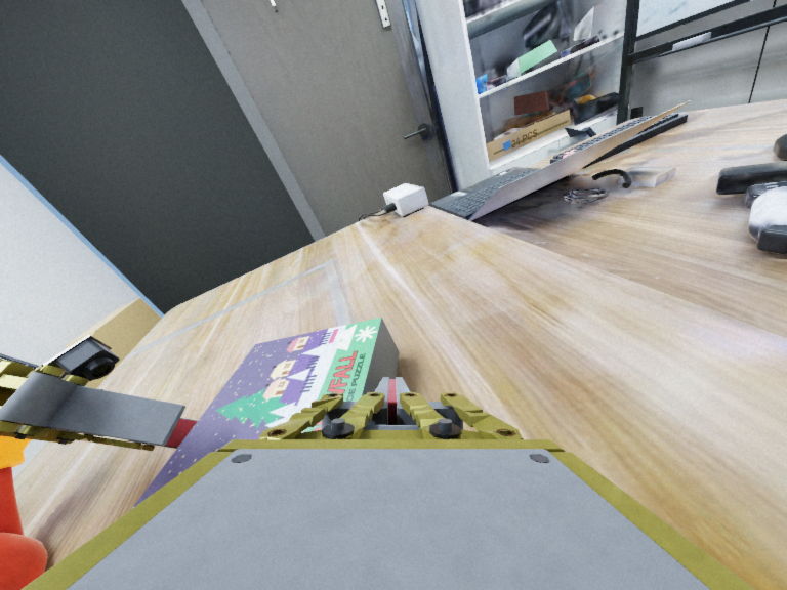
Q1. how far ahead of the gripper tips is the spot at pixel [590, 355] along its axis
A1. 0.4 inches

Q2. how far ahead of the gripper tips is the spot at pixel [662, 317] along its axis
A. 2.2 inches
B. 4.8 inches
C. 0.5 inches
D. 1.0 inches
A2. C

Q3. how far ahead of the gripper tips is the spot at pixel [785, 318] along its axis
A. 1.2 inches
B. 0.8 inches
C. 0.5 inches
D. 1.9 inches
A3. A

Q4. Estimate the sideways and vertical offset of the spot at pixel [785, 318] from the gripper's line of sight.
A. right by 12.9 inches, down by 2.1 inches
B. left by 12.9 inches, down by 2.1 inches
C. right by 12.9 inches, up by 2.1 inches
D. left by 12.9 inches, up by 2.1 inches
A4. C

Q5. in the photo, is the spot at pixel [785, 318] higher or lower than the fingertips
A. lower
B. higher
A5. B

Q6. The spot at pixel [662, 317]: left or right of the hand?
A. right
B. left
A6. A

